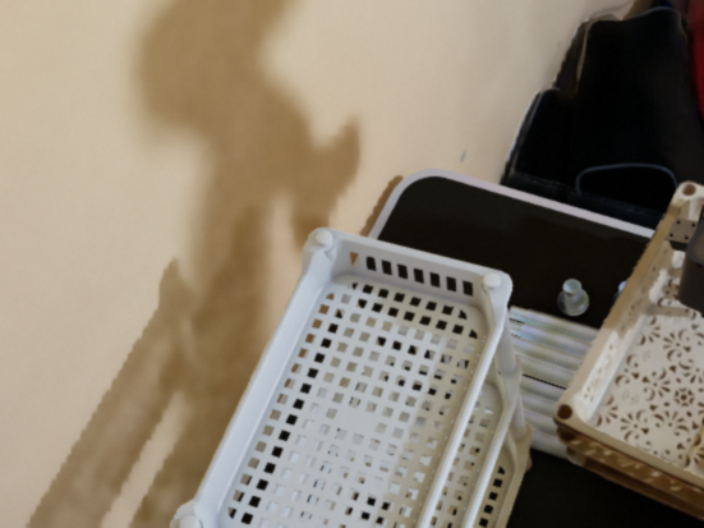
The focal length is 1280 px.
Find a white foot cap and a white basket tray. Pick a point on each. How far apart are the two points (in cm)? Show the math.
White foot cap: at (567, 303), depth ≈ 137.2 cm
White basket tray: at (321, 269), depth ≈ 104.2 cm
Gap across the image ≈ 24.0 cm
Depth gap = 137.2 - 104.2 = 33.0 cm
Straight-line distance = √(gap across the image² + depth gap²) = √(24.0² + 33.0²) = 40.8 cm
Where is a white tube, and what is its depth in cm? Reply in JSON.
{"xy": [587, 333], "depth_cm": 134.4}
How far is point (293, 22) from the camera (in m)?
1.179
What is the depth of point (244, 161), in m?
1.174
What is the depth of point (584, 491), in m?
1.271
